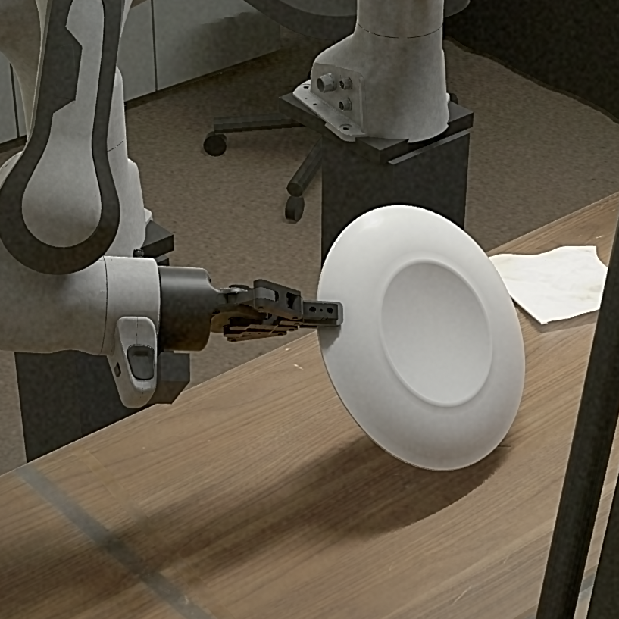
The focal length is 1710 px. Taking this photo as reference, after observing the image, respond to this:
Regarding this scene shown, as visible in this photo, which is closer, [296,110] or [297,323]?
[297,323]

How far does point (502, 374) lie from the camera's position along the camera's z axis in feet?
5.491

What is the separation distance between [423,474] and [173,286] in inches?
13.26

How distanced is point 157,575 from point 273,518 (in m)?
0.131

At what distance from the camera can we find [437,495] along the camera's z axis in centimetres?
164.0

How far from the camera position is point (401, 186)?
2.242 m

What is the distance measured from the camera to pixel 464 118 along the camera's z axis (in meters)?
2.285

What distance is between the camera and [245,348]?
3.403 m

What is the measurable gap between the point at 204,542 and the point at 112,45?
47.3 cm

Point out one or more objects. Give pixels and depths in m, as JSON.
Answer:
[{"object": "white plate", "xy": [439, 395], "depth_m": 1.613}]

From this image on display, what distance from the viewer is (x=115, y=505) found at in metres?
1.627

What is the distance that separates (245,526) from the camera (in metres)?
1.601

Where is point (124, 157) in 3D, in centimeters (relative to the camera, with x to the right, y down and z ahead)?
(-20.9, -17.1, 193.9)

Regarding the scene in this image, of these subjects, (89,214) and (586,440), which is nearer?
(586,440)

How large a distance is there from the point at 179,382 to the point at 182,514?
0.632 ft

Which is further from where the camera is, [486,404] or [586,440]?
[486,404]

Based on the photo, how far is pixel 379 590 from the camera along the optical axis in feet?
5.011

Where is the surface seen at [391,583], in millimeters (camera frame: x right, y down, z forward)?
(74, 246, 1536)
